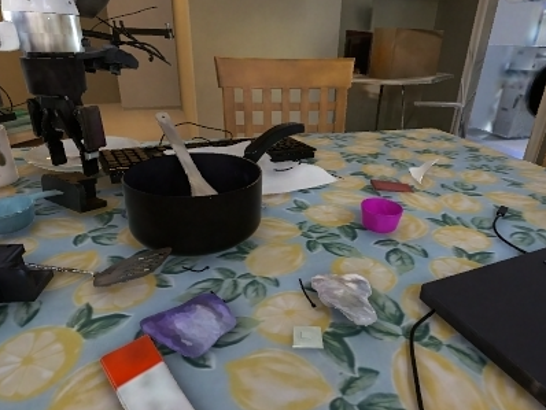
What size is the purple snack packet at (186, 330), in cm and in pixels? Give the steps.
Real size ≈ 6.9 cm
Opposite edges: (159, 342), (231, 312)
Apparent size = √((231 − 159)² + (342 − 312)²) = 78 px
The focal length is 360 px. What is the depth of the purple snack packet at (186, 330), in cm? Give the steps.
Depth = focal length × real size ÷ apparent size = 360 × 6.9 ÷ 78 = 31.8 cm
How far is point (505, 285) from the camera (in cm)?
38.4
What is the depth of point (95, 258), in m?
0.446
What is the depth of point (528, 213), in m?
0.591
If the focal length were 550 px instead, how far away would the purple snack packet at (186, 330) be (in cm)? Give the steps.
Depth = focal length × real size ÷ apparent size = 550 × 6.9 ÷ 78 = 48.7 cm
